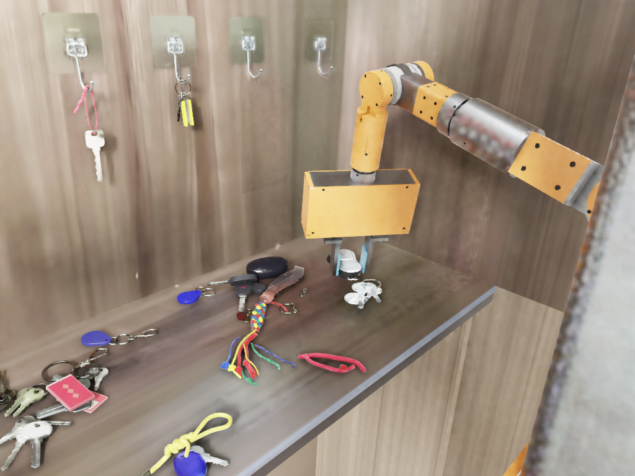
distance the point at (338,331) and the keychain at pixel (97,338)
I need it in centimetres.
31.7 cm.

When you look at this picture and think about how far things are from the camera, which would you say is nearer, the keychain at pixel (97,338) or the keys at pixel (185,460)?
The keys.

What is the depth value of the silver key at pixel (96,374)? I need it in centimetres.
61.5 cm.

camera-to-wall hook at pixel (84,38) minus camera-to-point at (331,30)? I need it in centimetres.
-29.0 cm.

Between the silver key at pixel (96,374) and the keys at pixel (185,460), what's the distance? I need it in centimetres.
18.3 cm.

